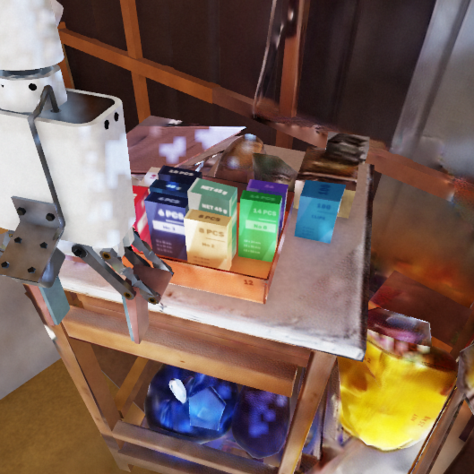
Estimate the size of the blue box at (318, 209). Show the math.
Actual size ≈ 8.8 cm
Opposite edges: (312, 240), (324, 181)
Size in the image = sqrt((324 - 312)^2 + (240 - 181)^2) = 60 px
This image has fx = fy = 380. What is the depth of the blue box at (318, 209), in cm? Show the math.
Distance = focal length * actual size / size in the image = 380 * 8.8 / 60 = 55.7 cm
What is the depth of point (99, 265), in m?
0.259
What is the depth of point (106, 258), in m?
0.253
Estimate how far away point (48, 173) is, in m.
0.204
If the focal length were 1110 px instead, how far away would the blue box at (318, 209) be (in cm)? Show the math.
Distance = focal length * actual size / size in the image = 1110 * 8.8 / 60 = 162.8 cm
